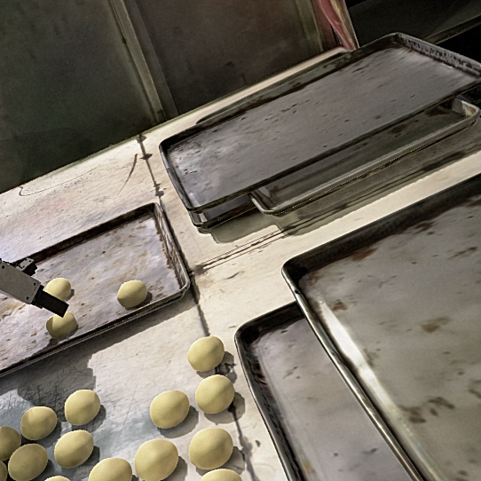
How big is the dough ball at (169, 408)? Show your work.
Actual size ~ 6.0 cm
Endpoints: (150, 418), (188, 399)
Size in pixels = sqrt((188 - 150)**2 + (418 - 399)**2) = 42 px
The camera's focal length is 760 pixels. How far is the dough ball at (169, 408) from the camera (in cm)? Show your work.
Distance = focal length * actual size / size in pixels = 760 * 6.0 / 42 = 108.6 cm
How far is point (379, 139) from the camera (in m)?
1.52
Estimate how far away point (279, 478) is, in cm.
91.2
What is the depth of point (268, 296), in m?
1.26
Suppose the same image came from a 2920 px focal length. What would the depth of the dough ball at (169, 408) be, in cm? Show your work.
Distance = focal length * actual size / size in pixels = 2920 * 6.0 / 42 = 417.1 cm
